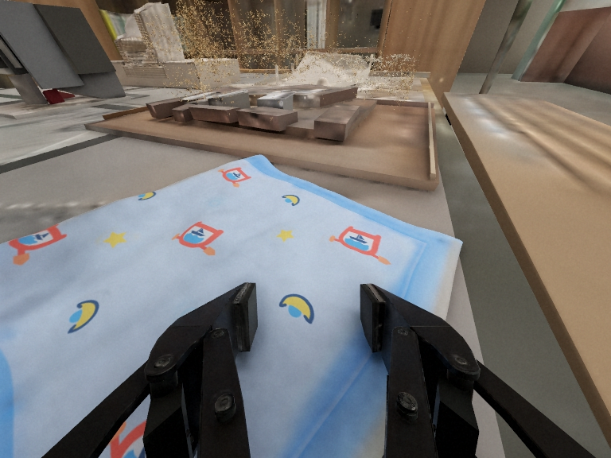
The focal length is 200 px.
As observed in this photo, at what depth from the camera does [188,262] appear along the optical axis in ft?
0.473

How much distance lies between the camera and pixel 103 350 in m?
0.105

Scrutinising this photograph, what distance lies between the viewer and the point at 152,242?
0.534 feet

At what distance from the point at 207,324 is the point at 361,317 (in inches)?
3.17

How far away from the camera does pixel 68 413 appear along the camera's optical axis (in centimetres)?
8.6

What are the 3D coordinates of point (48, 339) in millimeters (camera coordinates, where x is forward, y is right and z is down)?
(108, -140, 60)

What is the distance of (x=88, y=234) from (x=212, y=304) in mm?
157

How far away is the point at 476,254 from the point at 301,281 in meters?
0.141

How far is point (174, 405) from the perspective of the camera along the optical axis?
0.047 meters

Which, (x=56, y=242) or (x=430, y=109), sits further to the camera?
(x=430, y=109)

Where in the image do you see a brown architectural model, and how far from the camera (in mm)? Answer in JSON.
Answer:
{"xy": [210, 125], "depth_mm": 397}

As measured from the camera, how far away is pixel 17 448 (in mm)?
78

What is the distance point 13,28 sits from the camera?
47.6 cm

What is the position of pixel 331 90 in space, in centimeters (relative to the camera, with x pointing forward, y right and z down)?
(46.8, 6.1, -32.6)

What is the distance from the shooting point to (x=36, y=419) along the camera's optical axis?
85mm

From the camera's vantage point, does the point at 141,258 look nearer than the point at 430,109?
Yes

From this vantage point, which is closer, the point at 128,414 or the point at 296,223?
the point at 128,414

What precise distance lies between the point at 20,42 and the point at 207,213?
0.804m
